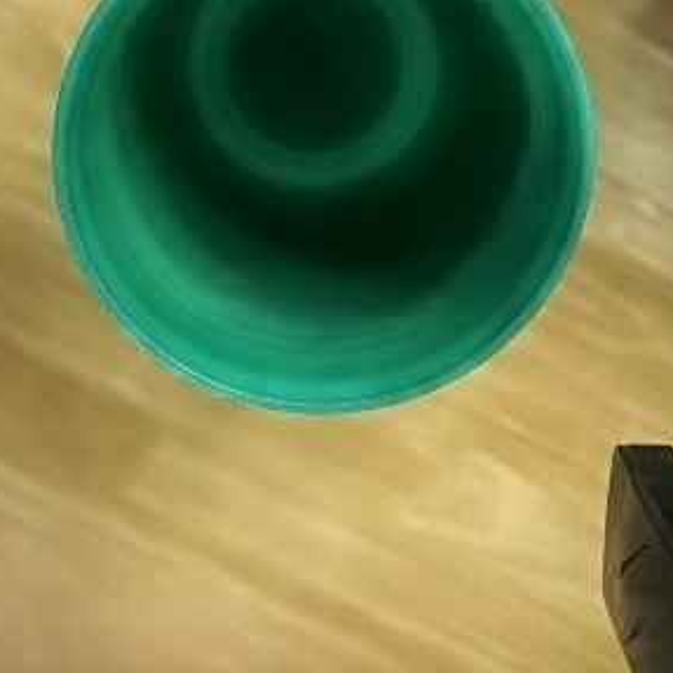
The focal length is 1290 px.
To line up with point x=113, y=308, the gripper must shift left.
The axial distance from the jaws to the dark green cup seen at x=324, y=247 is 0.073 meters.
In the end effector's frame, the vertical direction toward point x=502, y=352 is down.
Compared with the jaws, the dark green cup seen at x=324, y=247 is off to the right.
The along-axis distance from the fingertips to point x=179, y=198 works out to 0.066 meters.
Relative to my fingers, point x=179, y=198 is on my left.
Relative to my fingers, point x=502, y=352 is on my right.
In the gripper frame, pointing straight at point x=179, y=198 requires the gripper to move up.
